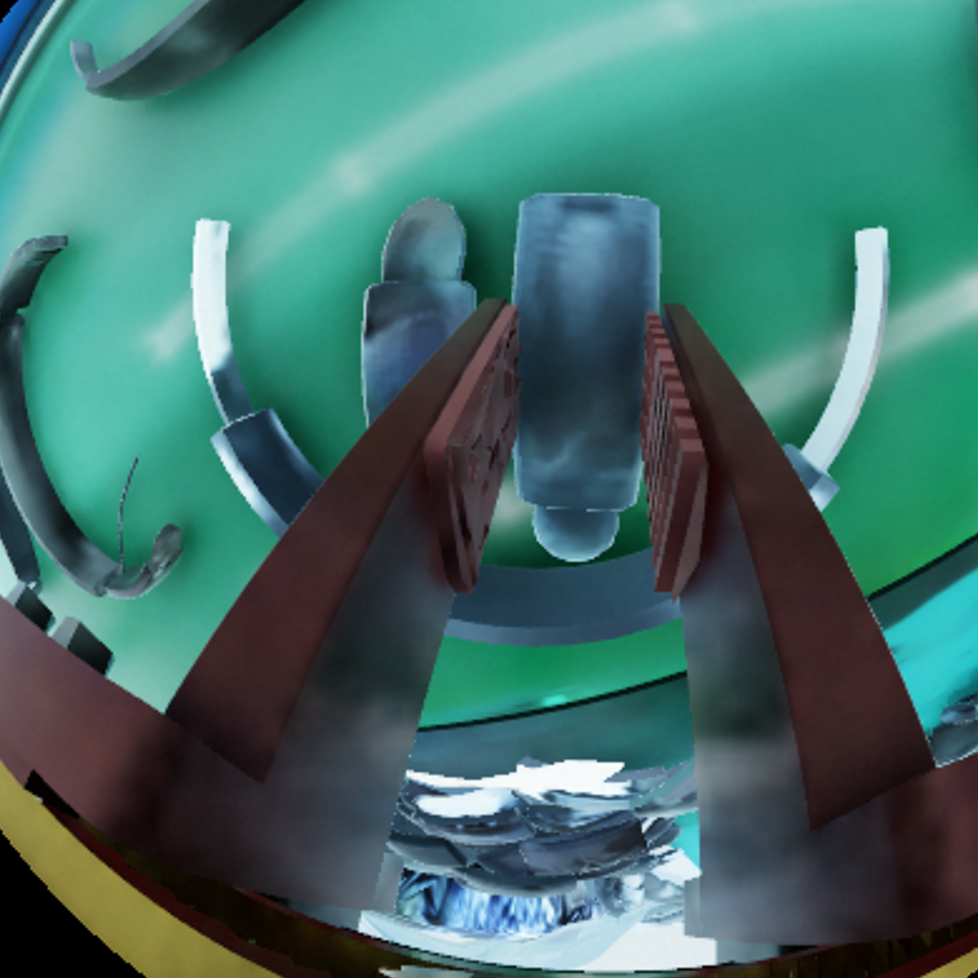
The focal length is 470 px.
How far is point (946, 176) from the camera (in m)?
0.09
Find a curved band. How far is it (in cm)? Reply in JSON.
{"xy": [575, 500], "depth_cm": 8.7}
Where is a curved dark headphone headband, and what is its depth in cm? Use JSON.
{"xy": [226, 18], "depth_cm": 7.4}
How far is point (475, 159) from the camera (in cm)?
10.4
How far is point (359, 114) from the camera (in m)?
0.10
